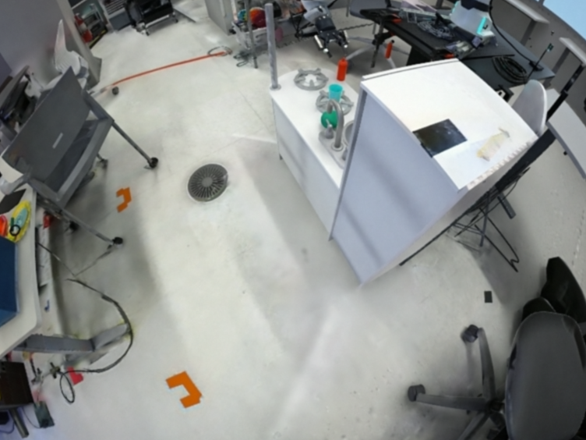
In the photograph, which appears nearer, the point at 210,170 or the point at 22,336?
the point at 22,336

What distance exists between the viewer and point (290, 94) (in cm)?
91.1

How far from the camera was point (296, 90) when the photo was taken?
0.920 m

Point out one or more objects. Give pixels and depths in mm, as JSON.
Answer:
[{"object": "tap spout", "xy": [330, 105], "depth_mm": 704}, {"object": "grey chair", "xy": [541, 349], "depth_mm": 454}]

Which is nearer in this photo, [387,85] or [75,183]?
[387,85]

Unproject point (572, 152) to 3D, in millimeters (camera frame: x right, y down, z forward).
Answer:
(1091, -265, 563)

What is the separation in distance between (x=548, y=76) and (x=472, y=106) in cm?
111.1

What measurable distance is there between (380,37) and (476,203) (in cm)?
72.6

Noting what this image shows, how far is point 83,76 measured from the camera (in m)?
1.253

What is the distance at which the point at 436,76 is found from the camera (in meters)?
0.397

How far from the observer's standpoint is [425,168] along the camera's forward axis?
14.83 inches

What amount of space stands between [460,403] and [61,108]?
194.4 cm

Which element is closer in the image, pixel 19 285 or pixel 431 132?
pixel 431 132

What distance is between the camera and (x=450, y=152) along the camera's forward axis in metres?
0.320

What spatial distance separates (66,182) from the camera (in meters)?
0.798

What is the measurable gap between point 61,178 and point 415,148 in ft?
4.460

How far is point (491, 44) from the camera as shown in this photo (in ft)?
2.365

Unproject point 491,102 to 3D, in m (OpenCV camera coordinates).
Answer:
(0.393, -0.233, 0.372)
